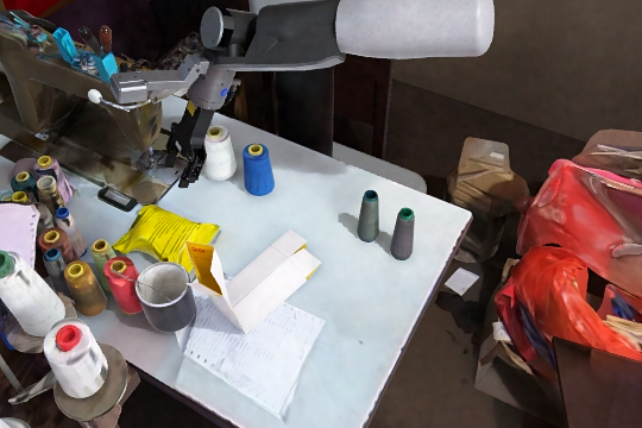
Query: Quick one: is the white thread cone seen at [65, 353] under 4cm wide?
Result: No
